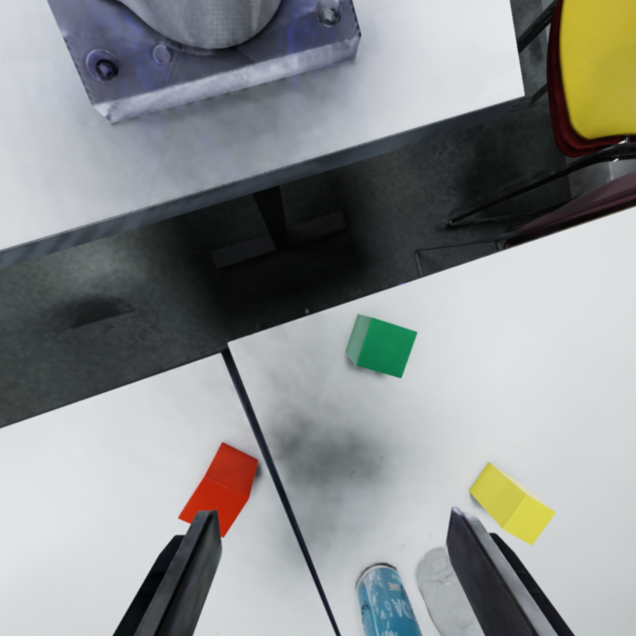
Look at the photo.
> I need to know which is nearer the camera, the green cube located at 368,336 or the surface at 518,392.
Looks like the green cube located at 368,336.
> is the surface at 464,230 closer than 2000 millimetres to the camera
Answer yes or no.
Yes
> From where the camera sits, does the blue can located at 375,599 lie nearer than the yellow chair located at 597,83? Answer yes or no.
Yes
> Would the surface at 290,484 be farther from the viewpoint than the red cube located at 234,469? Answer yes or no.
Yes
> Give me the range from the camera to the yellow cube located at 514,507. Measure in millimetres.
It's 239 millimetres away.
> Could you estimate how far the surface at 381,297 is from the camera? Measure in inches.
Approximately 9.8 inches.
